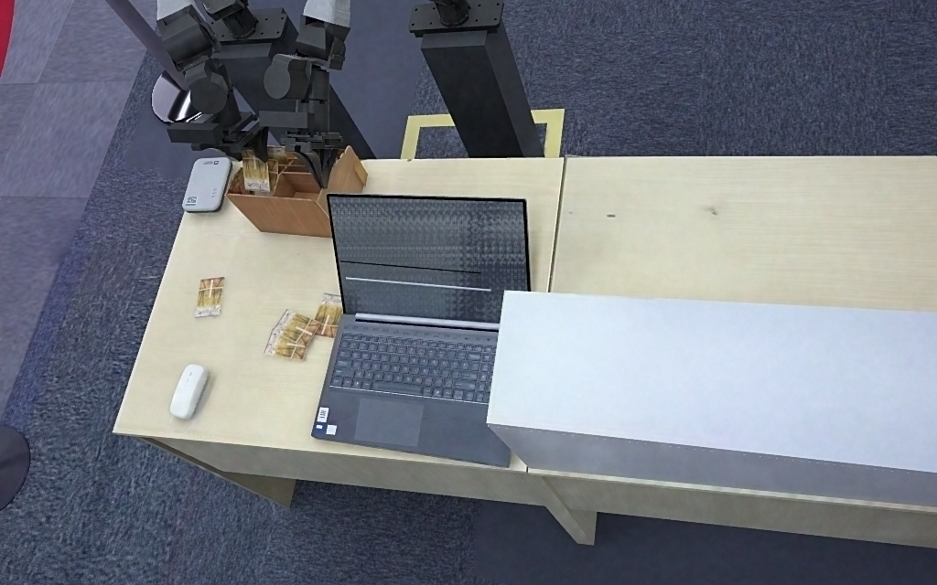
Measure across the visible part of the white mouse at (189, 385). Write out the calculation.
Actual size ≈ 10.0 cm
Edge pixels: (178, 416), (198, 365)
Size in pixels = √((198 - 178)² + (416 - 365)²) = 55 px
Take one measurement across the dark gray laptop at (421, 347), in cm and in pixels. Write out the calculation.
Actual size ≈ 43.5 cm
Edge pixels: (415, 454), (432, 195)
Size in pixels = √((432 - 415)² + (454 - 195)²) = 260 px
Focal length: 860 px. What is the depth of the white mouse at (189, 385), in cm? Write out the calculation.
Depth = focal length × actual size / size in pixels = 860 × 10.0 / 55 = 156.4 cm
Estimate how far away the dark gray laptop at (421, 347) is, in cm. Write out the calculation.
Depth = focal length × actual size / size in pixels = 860 × 43.5 / 260 = 143.9 cm
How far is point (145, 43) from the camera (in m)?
2.776
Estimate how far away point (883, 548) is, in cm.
187.7
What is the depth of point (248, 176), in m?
1.617
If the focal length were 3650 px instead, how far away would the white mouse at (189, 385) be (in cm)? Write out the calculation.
Depth = focal length × actual size / size in pixels = 3650 × 10.0 / 55 = 663.6 cm
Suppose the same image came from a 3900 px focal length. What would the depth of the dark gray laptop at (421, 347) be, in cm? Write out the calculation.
Depth = focal length × actual size / size in pixels = 3900 × 43.5 / 260 = 652.5 cm
